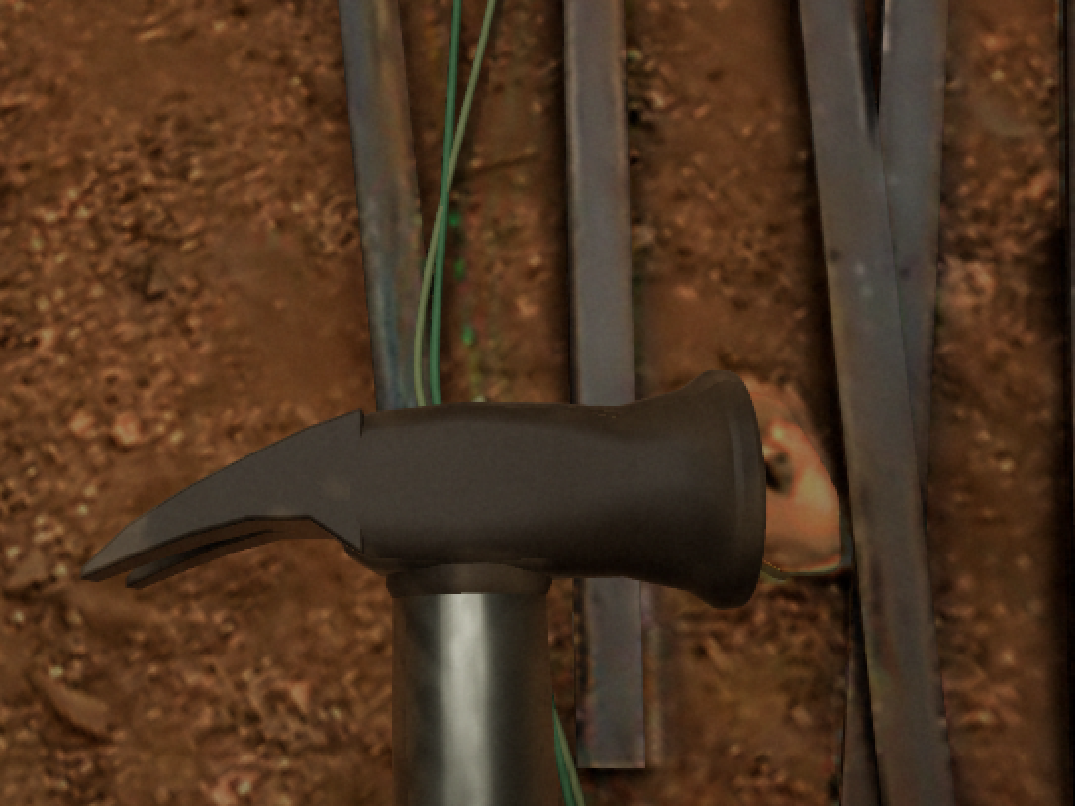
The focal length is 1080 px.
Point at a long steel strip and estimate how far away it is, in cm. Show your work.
Location: (373, 82)
Edges: (356, 194), (419, 188)
Size in the image = sqrt((419 - 356)^2 + (194 - 188)^2) = 63 px
Real size: about 1.9 cm
Depth = focal length * real size / size in the image = 1080 * 1.9 / 63 = 32.6 cm
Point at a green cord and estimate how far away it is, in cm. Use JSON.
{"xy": [450, 145], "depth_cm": 32.2}
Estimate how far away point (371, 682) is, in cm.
30.7
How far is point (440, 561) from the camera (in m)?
0.13
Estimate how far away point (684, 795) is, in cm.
29.6
